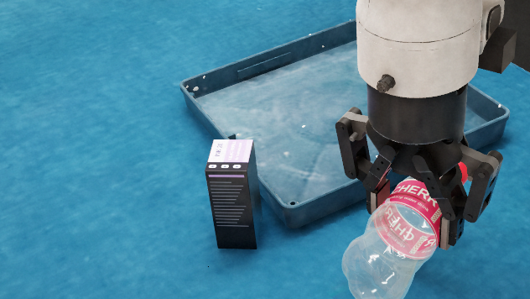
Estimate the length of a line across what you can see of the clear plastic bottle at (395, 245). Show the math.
Actual size ≈ 5.6 cm
Opposite edges: (366, 226), (423, 263)
Apparent size = sqrt((423 - 366)^2 + (263 - 226)^2) = 68 px
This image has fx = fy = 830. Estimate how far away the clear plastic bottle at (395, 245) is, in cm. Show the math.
Depth = focal length * actual size / apparent size = 830 * 5.6 / 68 = 68.4 cm
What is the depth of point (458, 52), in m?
0.573
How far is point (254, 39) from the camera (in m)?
1.126
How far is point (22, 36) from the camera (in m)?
1.208
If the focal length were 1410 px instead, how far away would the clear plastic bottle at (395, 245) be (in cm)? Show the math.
Depth = focal length * actual size / apparent size = 1410 * 5.6 / 68 = 116.1 cm
